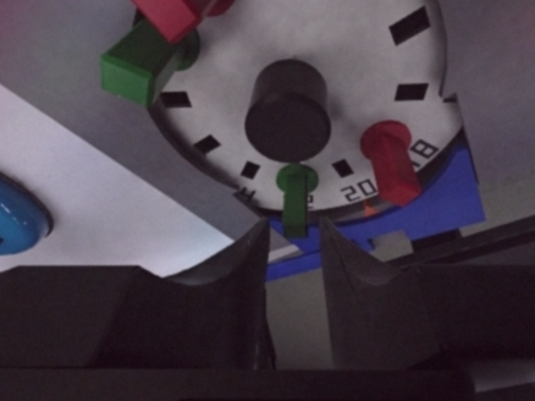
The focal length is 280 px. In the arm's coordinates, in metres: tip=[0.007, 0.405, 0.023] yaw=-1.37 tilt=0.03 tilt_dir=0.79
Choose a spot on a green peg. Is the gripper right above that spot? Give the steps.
Green peg: pixel (301, 175)
Going straight down, the gripper lands at: (295, 175)
Error right in the picture: about 0.004 m
Error up in the picture: about 0.002 m
Picture right, in the arm's axes = (cos(yaw), sin(yaw)) = (cos(-1.37), sin(-1.37)) = (0.199, -0.980)
Picture up, in the arm's axes = (-sin(yaw), cos(yaw)) = (0.980, 0.199)
Move = error right * picture right + error up * picture up = 0.004 * (0.199, -0.980) + 0.002 * (0.980, 0.199) = (0.003, -0.004) m
New position = tip + move = (0.007, 0.405) + (0.003, -0.004) = (0.010, 0.401) m
Length of the move = sqrt(0.003^2 + (-0.004)^2) = 0.005 m
Lined up (within 0.02 m)? 0.005 < 0.02, so yes
